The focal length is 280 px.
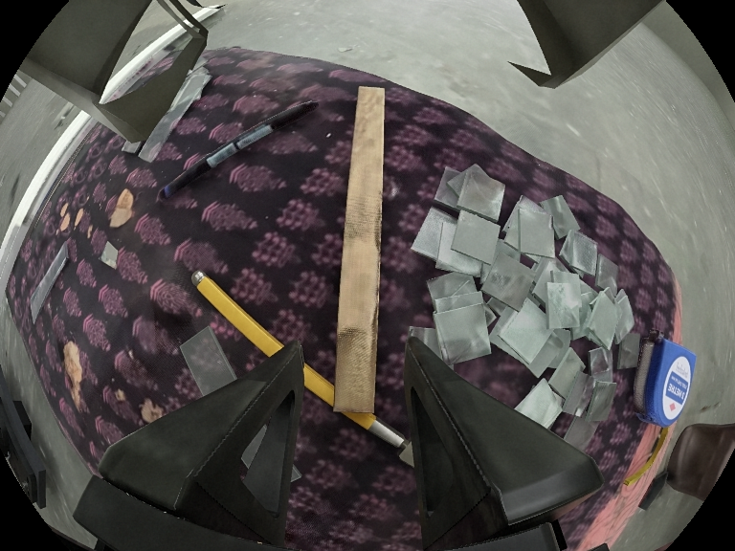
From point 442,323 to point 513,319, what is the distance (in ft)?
0.15

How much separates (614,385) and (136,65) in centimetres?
65.4

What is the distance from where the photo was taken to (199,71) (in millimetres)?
200

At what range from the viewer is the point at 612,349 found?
143 millimetres

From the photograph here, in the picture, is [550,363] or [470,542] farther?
[550,363]

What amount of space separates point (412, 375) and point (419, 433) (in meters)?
0.02

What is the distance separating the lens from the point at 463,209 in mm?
154

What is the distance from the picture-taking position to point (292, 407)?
81mm

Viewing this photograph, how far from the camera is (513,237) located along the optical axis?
15.0cm

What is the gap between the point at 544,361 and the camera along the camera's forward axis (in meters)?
0.14

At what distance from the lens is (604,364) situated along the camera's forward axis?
0.14 metres

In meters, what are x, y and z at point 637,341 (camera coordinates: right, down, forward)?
(0.212, 0.051, 0.142)

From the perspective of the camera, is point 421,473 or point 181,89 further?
point 181,89

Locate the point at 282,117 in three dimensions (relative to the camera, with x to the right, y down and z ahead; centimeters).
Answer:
(-5.9, -11.0, 16.6)

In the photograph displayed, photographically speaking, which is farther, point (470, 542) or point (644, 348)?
point (644, 348)

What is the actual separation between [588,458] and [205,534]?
0.05m

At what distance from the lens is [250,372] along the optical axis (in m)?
0.07
